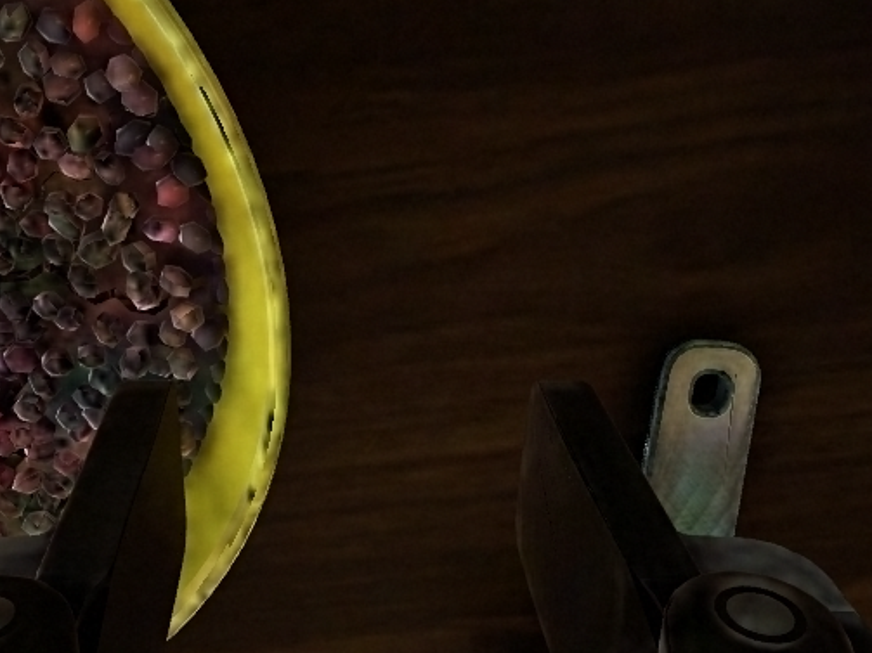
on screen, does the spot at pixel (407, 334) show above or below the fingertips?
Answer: above
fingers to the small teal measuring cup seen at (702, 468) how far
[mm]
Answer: 137 mm
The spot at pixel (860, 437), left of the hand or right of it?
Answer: right
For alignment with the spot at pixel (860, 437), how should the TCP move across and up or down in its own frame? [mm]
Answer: 123 mm right / 59 mm down
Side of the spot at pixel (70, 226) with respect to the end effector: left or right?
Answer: left
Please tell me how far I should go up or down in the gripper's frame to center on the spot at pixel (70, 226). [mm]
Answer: 10 mm up
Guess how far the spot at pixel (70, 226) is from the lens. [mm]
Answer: 161 mm
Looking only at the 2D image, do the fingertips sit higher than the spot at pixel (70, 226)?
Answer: no
